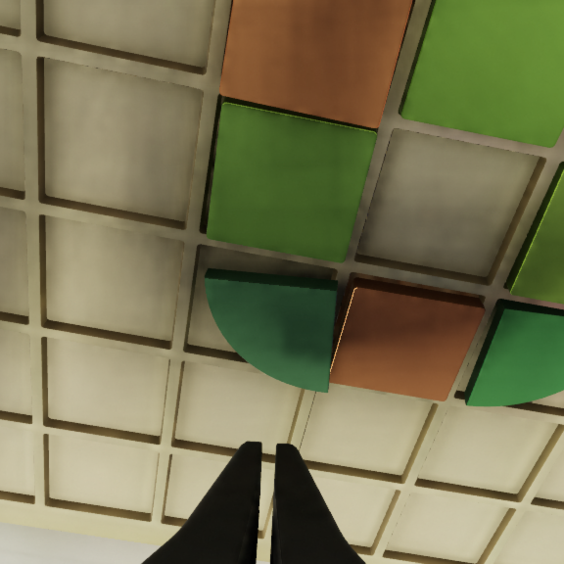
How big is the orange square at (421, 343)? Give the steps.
Actual size ≈ 2.6 cm
Edges: (338, 329), (467, 351)
Apparent size = √((467 - 338)² + (351 - 329)²) = 131 px
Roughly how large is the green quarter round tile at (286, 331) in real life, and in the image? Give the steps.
Actual size ≈ 2.3 cm
Edges: (217, 325), (332, 336)
Apparent size = √((332 - 217)² + (336 - 325)²) = 116 px
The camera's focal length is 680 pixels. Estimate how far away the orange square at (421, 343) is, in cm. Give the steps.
Distance from the camera = focal length × actual size / apparent size = 680 × 2.6 / 131 = 13.5 cm
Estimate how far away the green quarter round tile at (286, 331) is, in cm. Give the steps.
Distance from the camera = focal length × actual size / apparent size = 680 × 2.3 / 116 = 13.5 cm
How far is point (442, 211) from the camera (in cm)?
12.4
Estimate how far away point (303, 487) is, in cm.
9.3
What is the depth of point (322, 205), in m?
0.120
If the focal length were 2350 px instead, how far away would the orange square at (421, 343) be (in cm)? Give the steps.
Distance from the camera = focal length × actual size / apparent size = 2350 × 2.6 / 131 = 46.6 cm
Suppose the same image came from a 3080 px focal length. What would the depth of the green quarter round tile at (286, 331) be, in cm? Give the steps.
Distance from the camera = focal length × actual size / apparent size = 3080 × 2.3 / 116 = 61.1 cm
